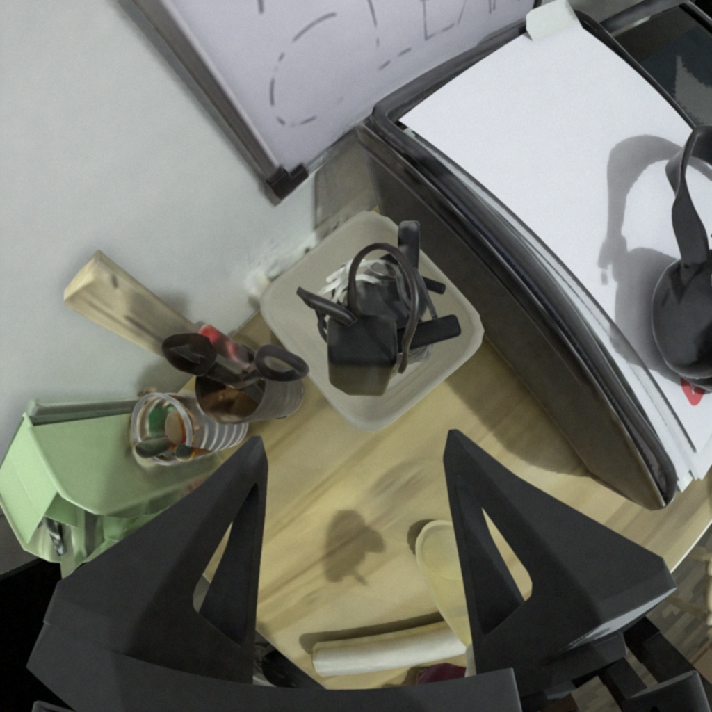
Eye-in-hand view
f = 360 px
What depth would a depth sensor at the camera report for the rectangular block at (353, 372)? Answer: That's 22.0 cm.
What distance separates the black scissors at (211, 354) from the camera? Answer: Roughly 21.7 cm from the viewpoint.
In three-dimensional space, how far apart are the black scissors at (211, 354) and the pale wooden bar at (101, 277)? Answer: I'd say 8.8 cm.
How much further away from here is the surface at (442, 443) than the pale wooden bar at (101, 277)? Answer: About 18.1 cm.
